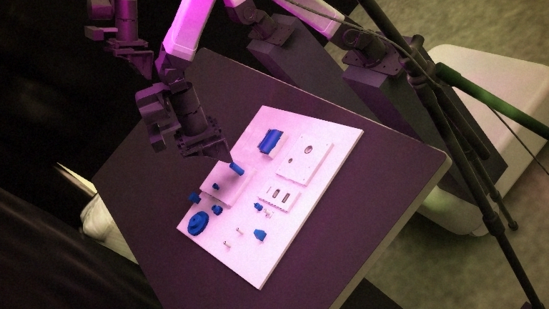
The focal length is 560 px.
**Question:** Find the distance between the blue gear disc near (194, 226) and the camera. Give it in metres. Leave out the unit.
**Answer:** 1.32

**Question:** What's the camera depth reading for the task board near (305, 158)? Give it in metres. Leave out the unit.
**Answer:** 1.21

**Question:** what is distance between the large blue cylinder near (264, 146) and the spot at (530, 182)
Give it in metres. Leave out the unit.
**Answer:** 0.92

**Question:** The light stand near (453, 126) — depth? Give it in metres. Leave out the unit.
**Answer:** 1.13

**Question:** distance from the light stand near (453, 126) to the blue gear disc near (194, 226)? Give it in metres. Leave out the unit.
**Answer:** 0.62

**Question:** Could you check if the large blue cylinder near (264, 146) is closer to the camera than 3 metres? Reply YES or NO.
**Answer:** YES

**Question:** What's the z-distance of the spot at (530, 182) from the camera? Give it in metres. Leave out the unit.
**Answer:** 1.72

